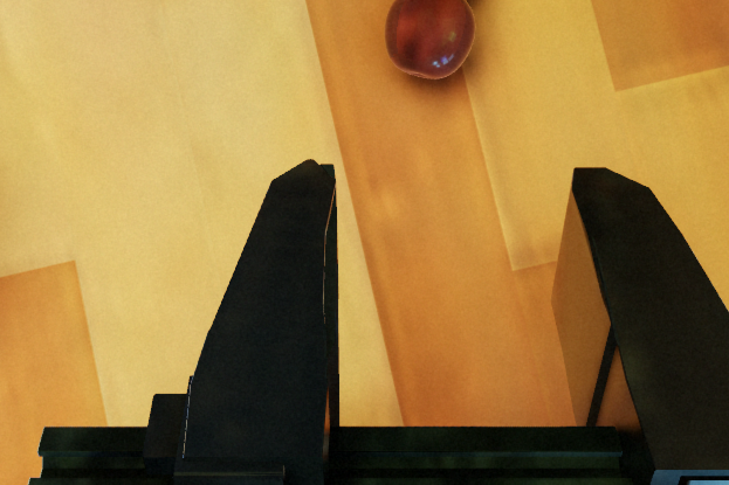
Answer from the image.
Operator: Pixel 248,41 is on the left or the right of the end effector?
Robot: left
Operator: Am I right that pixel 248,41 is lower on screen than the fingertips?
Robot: no
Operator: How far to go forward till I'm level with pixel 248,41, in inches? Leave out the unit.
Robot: 2.8
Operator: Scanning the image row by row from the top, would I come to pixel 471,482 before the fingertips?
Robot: no
